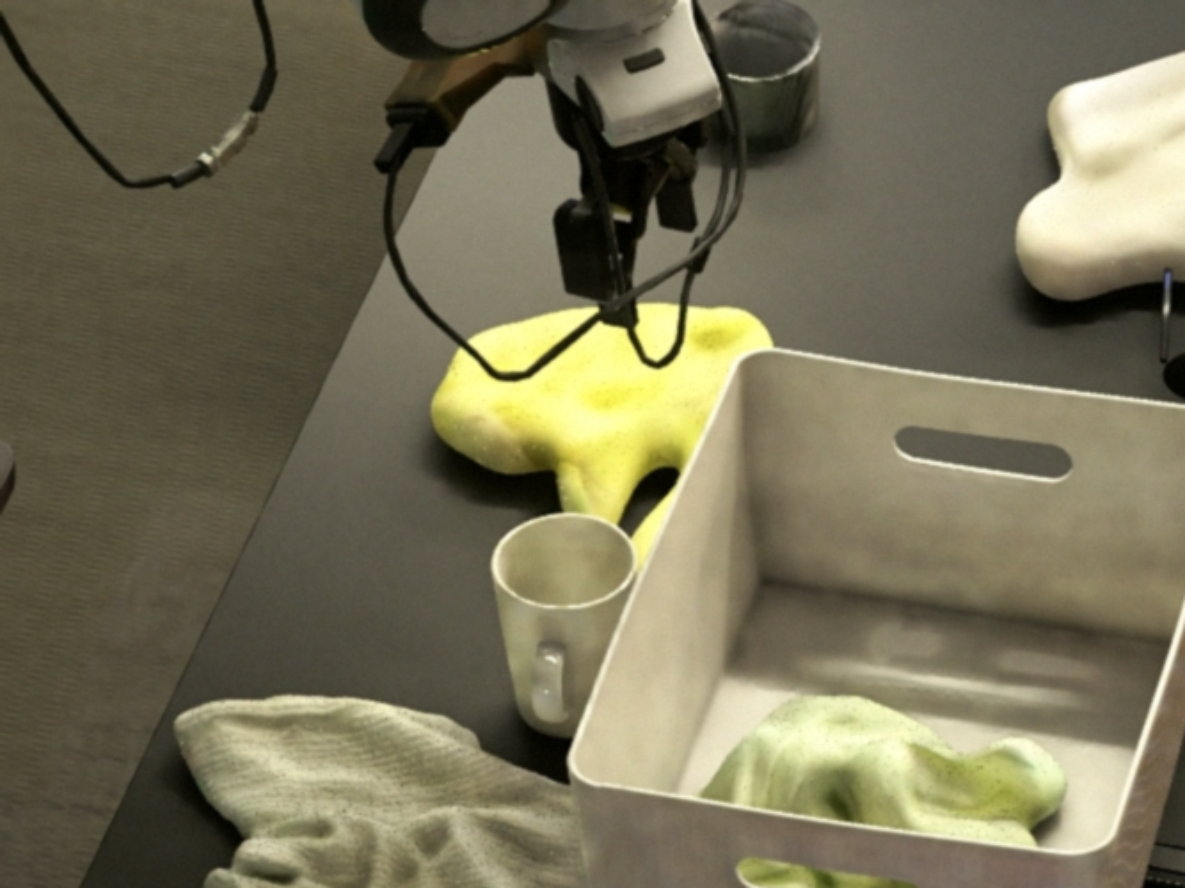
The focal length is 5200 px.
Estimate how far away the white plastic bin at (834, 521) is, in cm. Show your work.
True size ≈ 31.3 cm
Opposite edges: (607, 649), (1181, 744)
Apparent size = √((1181 − 607)² + (744 − 649)²) = 582 px
Distance = focal length × true size ÷ apparent size = 5200 × 31.3 ÷ 582 = 279.7 cm
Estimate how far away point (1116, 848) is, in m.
2.66
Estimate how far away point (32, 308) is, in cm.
446.2
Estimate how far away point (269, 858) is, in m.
2.83
